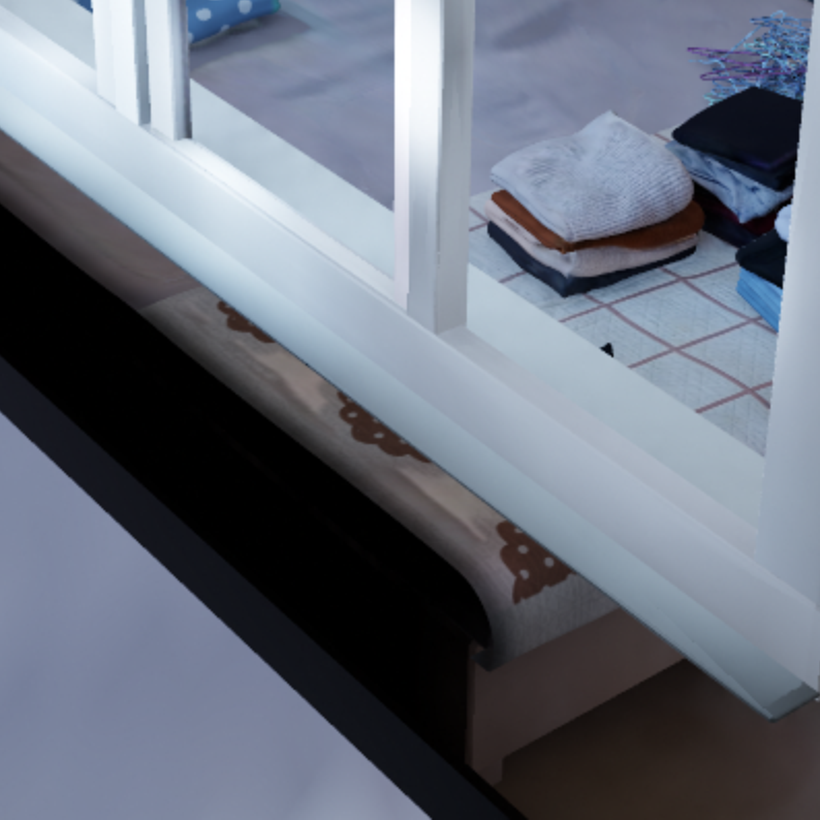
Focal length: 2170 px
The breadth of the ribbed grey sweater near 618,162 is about 0.28 m.
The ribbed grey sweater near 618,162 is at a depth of 3.75 m.
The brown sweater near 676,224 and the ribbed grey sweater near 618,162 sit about 0.15 m from each other.
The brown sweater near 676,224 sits 3.78 m from the camera.
